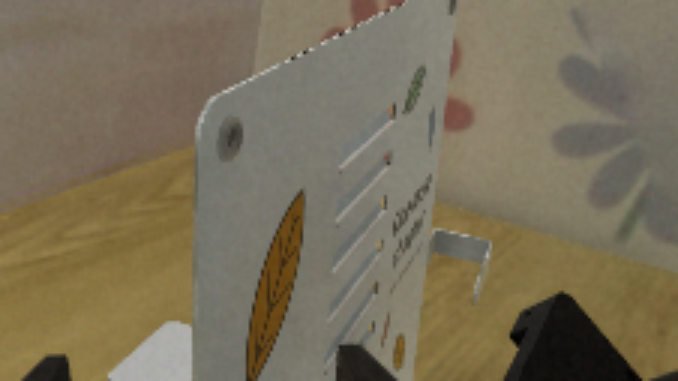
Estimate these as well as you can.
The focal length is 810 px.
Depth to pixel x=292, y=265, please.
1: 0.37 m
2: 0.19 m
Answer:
2
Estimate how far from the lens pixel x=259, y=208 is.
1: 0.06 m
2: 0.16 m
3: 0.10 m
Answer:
2
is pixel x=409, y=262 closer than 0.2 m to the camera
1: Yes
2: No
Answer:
2
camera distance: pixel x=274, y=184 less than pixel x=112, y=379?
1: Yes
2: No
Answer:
1
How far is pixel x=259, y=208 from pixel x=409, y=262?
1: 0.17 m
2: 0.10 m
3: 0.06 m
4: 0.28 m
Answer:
1
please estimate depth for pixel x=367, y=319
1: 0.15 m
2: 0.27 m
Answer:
2
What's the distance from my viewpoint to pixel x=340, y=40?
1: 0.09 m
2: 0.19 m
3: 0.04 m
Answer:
2
